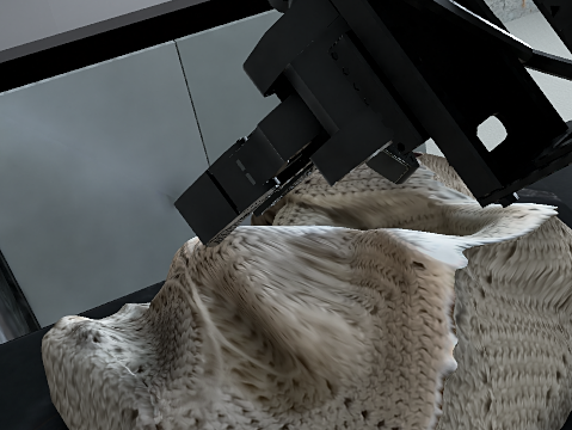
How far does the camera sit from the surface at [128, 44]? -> 169.7 cm
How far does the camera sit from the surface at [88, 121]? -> 125.9 cm
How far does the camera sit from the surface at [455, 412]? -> 36.5 cm
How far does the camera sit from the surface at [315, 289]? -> 40.6 cm
